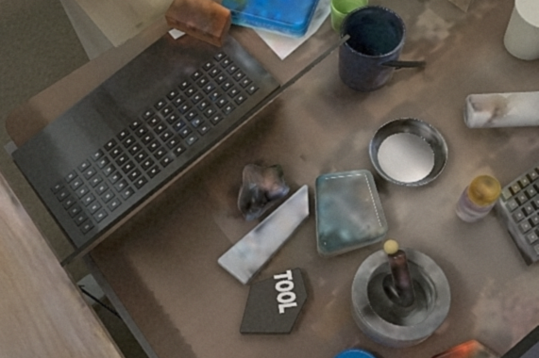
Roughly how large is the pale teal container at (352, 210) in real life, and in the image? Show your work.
True span ≈ 9.7 cm
Edges: (333, 173), (355, 248)
Span in the image = √((355 − 333)² + (248 − 173)²) = 78 px
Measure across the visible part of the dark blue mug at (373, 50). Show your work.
True span ≈ 11.0 cm
Edges: (353, 10), (389, 81)
Span in the image = √((389 − 353)² + (81 − 10)²) = 80 px
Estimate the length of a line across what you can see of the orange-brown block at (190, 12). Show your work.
True span ≈ 9.1 cm
Edges: (171, 3), (227, 31)
Span in the image = √((227 − 171)² + (31 − 3)²) = 63 px
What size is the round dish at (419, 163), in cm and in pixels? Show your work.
True span ≈ 9.9 cm
Edges: (369, 152), (448, 152)
Span in the image = 448 − 369 = 79 px
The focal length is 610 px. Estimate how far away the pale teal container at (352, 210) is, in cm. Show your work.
Distance from the camera = focal length × true span ÷ span in the image = 610 × 9.7 ÷ 78 = 75.9 cm
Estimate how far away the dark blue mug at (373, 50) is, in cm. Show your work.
Distance from the camera = focal length × true span ÷ span in the image = 610 × 11.0 ÷ 80 = 83.9 cm
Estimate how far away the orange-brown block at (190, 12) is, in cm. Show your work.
Distance from the camera = focal length × true span ÷ span in the image = 610 × 9.1 ÷ 63 = 88.1 cm
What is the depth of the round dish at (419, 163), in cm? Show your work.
Distance from the camera = focal length × true span ÷ span in the image = 610 × 9.9 ÷ 79 = 76.4 cm
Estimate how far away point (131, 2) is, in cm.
94.9
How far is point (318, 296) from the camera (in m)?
0.744
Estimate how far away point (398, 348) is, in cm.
71.3
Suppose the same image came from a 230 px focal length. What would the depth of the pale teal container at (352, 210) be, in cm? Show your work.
Distance from the camera = focal length × true span ÷ span in the image = 230 × 9.7 ÷ 78 = 28.6 cm
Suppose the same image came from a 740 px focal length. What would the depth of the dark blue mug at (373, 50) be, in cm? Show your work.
Distance from the camera = focal length × true span ÷ span in the image = 740 × 11.0 ÷ 80 = 101.8 cm
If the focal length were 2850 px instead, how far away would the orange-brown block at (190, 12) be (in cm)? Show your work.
Distance from the camera = focal length × true span ÷ span in the image = 2850 × 9.1 ÷ 63 = 411.7 cm
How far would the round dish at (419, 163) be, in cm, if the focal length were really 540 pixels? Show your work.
Distance from the camera = focal length × true span ÷ span in the image = 540 × 9.9 ÷ 79 = 67.7 cm
